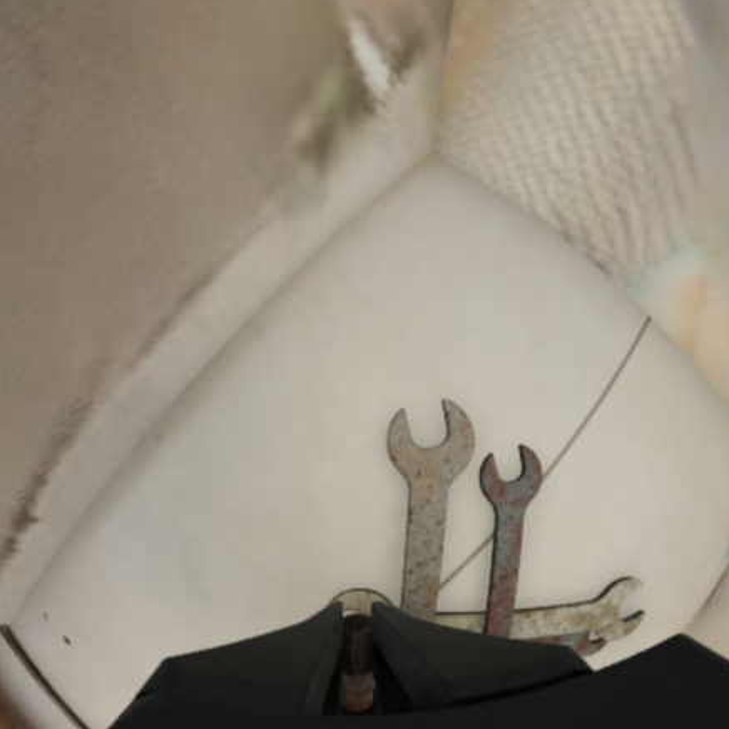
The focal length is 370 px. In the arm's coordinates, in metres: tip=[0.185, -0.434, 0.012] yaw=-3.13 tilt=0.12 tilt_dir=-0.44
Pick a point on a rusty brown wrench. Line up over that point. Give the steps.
Rusty brown wrench: pixel (502, 579)
Spot straight below the gripper: (361, 591)
Gap right in the picture ≈ 0.050 m
Gap up in the picture ≈ 0.004 m
Picture right, in the arm's axes = (cos(yaw), sin(yaw)) = (cos(-3.13), sin(-3.13)) = (-1.000, -0.012)
Picture up, in the arm's axes = (-sin(yaw), cos(yaw)) = (0.012, -1.000)
Move = gap right × picture right + gap up × picture up = 0.050 × (-1.000, -0.012) + 0.004 × (0.012, -1.000) = (-0.050, -0.005) m
New position = tip + move = (0.185, -0.434) + (-0.050, -0.005) = (0.135, -0.439) m
Distance to move = √((-0.050)² + (-0.005)²) = 0.050 m
Lined up before the move (within 0.02 m)? 0.050 ≥ 0.02, so no
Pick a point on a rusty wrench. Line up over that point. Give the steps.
Rusty wrench: pixel (418, 576)
Spot straight below the gripper: (361, 591)
Gap right in the picture ≈ 0.020 m
Gap up in the picture ≈ 0.009 m
Picture right, in the arm's axes = (cos(yaw), sin(yaw)) = (cos(-3.13), sin(-3.13)) = (-1.000, -0.012)
Picture up, in the arm's axes = (-sin(yaw), cos(yaw)) = (0.012, -1.000)
Move = gap right × picture right + gap up × picture up = 0.020 × (-1.000, -0.012) + 0.009 × (0.012, -1.000) = (-0.020, -0.009) m
New position = tip + move = (0.185, -0.434) + (-0.020, -0.009) = (0.165, -0.443) m
Distance to move = √((-0.020)² + (-0.009)²) = 0.022 m
Lined up before the move (within 0.02 m)? 0.022 ≥ 0.02, so no
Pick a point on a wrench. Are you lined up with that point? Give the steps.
Wrench: pixel (592, 617)
Spot straight below the gripper: (361, 591)
Gap right in the picture ≈ 0.093 m
Gap up in the picture ≈ -0.021 m
Picture right, in the arm's axes = (cos(yaw), sin(yaw)) = (cos(-3.13), sin(-3.13)) = (-1.000, -0.012)
Picture up, in the arm's axes = (-sin(yaw), cos(yaw)) = (0.012, -1.000)
Move = gap right × picture right + gap up × picture up = 0.093 × (-1.000, -0.012) + (-0.021) × (0.012, -1.000) = (-0.093, 0.020) m
New position = tip + move = (0.185, -0.434) + (-0.093, 0.020) = (0.092, -0.414) m
Distance to move = √((-0.093)² + 0.020²) = 0.095 m
Lined up (within 0.02 m)? 0.095 ≥ 0.02, so no
